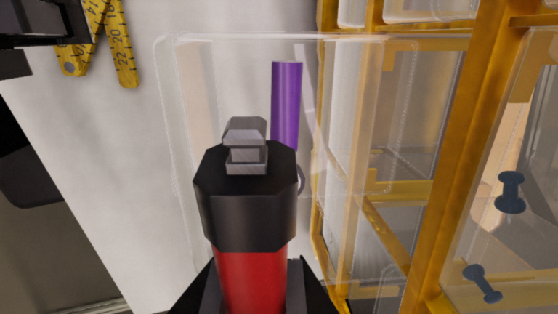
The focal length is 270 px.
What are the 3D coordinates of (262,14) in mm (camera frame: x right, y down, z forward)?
(-16, -141, 264)

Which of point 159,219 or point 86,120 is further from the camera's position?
point 159,219

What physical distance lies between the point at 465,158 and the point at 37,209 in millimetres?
1346

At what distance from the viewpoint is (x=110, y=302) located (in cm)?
119.2

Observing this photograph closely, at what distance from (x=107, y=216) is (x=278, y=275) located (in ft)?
1.14

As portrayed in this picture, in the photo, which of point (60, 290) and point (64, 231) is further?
point (60, 290)

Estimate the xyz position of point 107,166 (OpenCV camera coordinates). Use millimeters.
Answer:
(-201, 11, 313)

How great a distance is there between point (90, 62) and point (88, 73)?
12 millimetres

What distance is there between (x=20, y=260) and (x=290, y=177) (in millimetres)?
1535

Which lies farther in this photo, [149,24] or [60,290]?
[60,290]

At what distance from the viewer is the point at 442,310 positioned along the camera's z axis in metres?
0.13

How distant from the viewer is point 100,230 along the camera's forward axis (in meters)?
0.35

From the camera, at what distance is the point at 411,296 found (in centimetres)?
13.7

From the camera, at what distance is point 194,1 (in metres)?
0.25

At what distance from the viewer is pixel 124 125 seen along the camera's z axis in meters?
0.29

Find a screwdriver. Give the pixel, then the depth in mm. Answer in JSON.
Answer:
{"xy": [264, 206], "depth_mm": 55}

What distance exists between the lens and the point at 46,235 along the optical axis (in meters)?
1.05

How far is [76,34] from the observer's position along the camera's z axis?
0.560 feet
